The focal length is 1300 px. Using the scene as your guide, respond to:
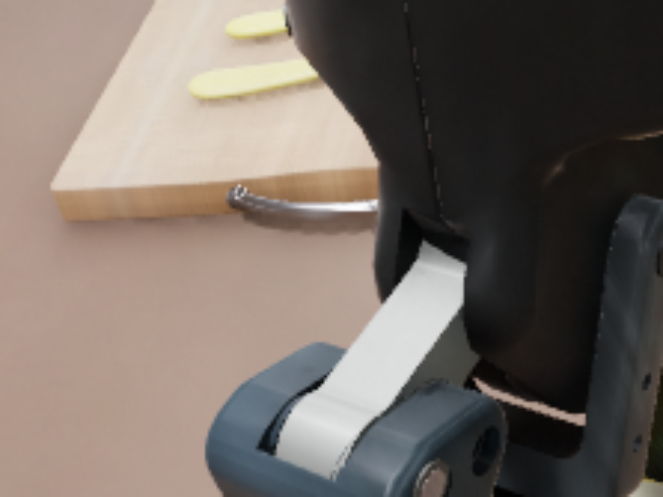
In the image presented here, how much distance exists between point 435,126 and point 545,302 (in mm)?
26

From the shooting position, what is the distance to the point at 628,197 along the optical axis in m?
0.164

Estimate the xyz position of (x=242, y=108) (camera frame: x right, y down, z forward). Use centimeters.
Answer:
(-3.9, -6.1, 58.6)

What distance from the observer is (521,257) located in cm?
14.6

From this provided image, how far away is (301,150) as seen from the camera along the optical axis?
1.804ft

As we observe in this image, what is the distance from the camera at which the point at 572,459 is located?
171 millimetres

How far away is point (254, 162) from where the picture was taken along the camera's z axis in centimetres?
54.9

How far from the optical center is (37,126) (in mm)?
645

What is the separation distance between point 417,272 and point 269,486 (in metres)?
0.031

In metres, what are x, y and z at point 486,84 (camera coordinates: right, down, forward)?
(0.016, -0.017, 0.135)

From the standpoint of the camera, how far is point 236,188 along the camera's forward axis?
0.542 m

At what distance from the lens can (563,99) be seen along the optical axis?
13.3 cm
